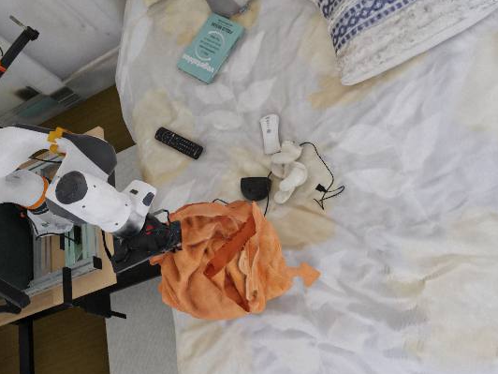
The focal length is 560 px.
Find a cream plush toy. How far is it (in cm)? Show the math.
Pixel: (288, 150)
Edges: (285, 140), (292, 193)
Apparent size = √((292 − 285)² + (193 − 140)²) = 53 px
Physical size ≈ 16.7 cm
Distance = focal length × physical size ÷ apparent size = 560 × 16.7 ÷ 53 = 176.5 cm
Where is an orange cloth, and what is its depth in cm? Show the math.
Pixel: (194, 290)
Edges: (160, 291), (275, 231)
Apparent size = √((275 − 160)² + (291 − 231)²) = 130 px
Physical size ≈ 33.3 cm
Distance = focal length × physical size ÷ apparent size = 560 × 33.3 ÷ 130 = 143.4 cm
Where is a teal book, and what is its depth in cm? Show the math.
Pixel: (210, 48)
Edges: (192, 75), (229, 19)
Apparent size = √((229 − 192)² + (75 − 19)²) = 67 px
Physical size ≈ 24.3 cm
Distance = focal length × physical size ÷ apparent size = 560 × 24.3 ÷ 67 = 203.1 cm
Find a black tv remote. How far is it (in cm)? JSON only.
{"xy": [182, 142], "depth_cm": 191.4}
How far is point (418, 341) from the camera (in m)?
1.379
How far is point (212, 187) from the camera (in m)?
1.836
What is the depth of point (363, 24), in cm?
165.2
